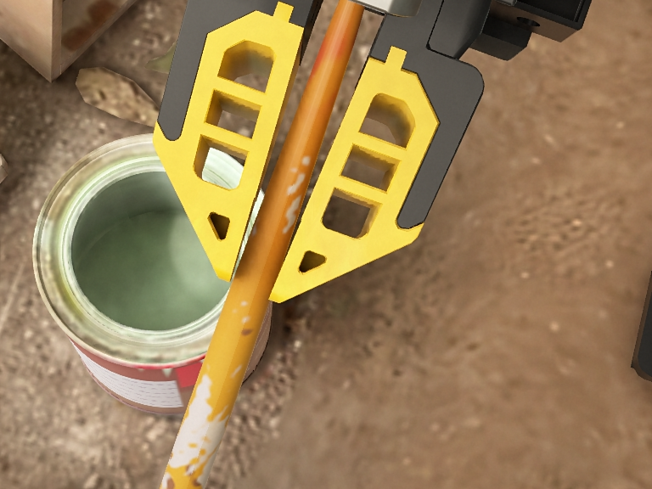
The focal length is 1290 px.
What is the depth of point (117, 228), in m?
0.755
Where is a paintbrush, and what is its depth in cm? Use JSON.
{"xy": [256, 283], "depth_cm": 30.4}
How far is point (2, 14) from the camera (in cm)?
76.0
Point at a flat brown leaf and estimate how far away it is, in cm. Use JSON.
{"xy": [122, 100], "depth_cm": 80.1}
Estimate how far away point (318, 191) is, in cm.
28.4
